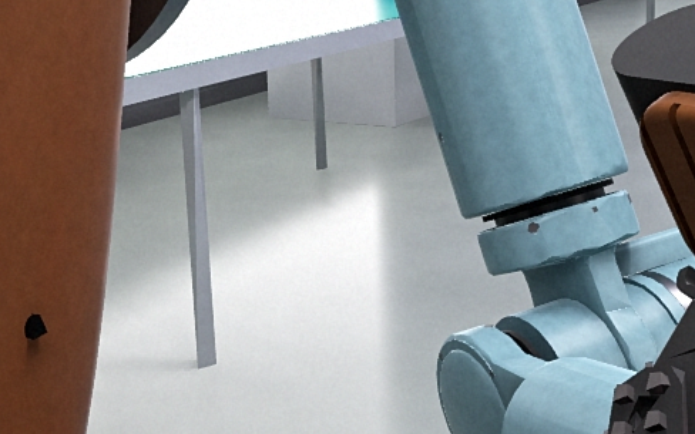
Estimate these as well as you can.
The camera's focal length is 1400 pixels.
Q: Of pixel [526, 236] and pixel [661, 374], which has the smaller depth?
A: Pixel [661, 374]
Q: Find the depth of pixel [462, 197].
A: Approx. 65.6 cm
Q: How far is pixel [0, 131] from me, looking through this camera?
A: Approx. 38.2 cm
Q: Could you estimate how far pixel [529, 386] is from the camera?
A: Approx. 57.2 cm
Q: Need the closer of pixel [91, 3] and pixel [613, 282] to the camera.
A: Pixel [91, 3]
